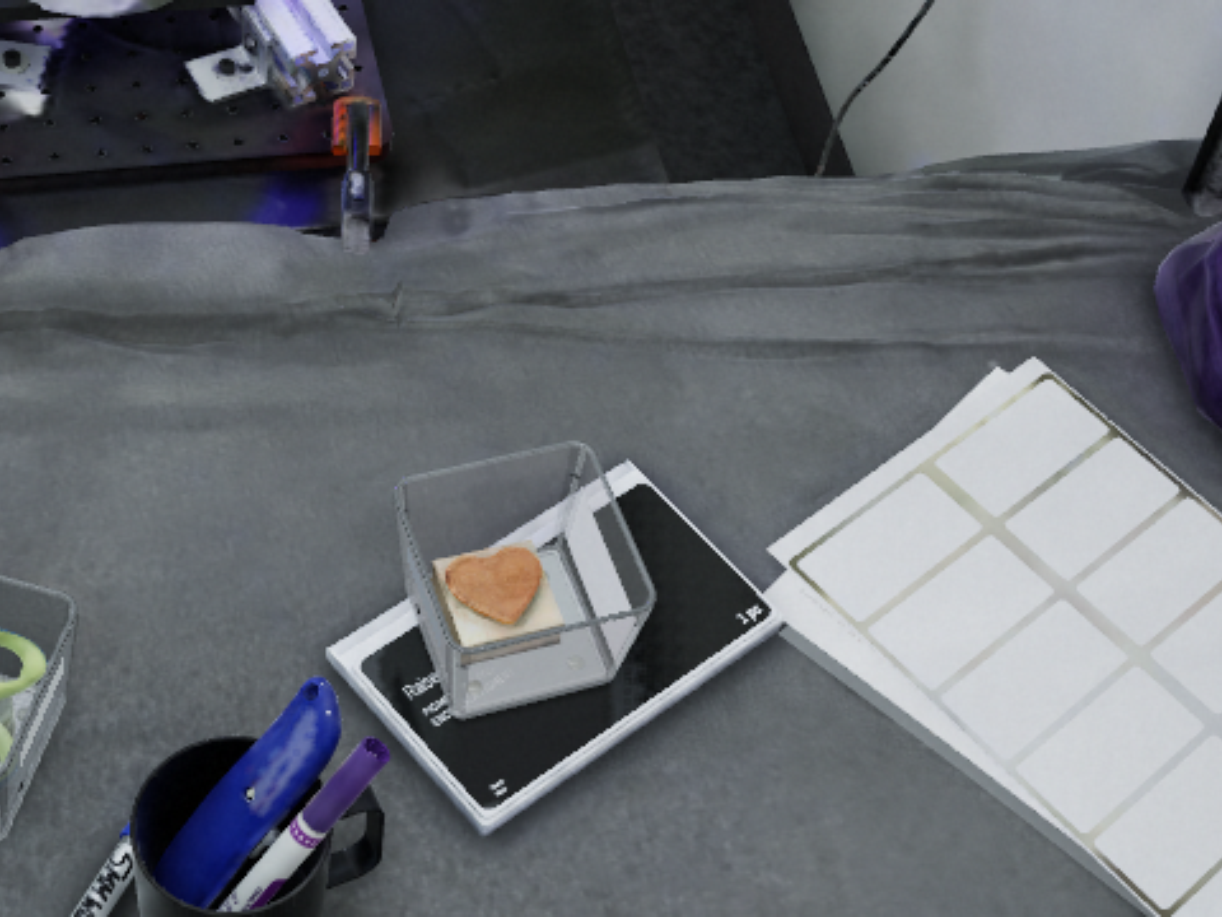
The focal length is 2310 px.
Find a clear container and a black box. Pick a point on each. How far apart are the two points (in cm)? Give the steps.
Clear container: at (492, 497), depth ~ 111.1 cm
Black box: at (487, 775), depth ~ 108.1 cm
Difference in the image plane ~ 12.9 cm
Depth difference = 111.1 - 108.1 = 3.0 cm
Distance = sqrt(difference in the image plane**2 + depth difference**2) = sqrt(12.9**2 + 3.0**2) = 13.2 cm
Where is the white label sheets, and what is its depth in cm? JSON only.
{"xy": [1017, 569], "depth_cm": 120.5}
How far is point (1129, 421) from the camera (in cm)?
127.6
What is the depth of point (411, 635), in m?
1.121
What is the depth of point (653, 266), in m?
1.287
